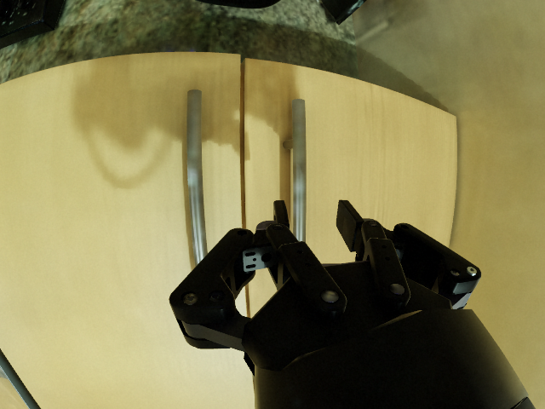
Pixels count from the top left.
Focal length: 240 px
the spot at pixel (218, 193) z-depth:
215 mm
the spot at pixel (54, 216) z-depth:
159 mm
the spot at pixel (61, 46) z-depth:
309 mm
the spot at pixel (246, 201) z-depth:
225 mm
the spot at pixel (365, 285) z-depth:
85 mm
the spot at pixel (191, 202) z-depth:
178 mm
